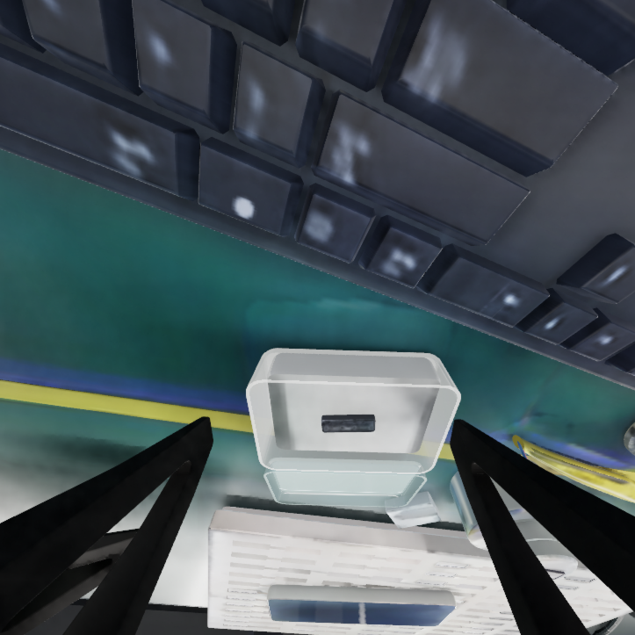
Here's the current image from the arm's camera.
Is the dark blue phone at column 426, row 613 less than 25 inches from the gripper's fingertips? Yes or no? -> yes
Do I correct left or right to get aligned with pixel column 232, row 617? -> Pretty sure it's left.
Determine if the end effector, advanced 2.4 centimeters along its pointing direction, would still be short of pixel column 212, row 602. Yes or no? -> yes
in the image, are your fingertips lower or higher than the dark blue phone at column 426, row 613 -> In the image, the fingertips appear higher than the dark blue phone at column 426, row 613.
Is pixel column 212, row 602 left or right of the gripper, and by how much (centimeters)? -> 12 centimeters left or so.
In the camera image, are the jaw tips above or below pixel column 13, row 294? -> The jaw tips appear below pixel column 13, row 294 in the camera image.
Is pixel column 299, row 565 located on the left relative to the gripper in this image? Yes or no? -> yes
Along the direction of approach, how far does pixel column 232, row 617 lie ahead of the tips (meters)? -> Around 0.06 meters forward.
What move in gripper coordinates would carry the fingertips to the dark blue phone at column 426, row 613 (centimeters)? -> The gripper should go 8 centimeters right, 24 centimeters down and 4 centimeters forward.
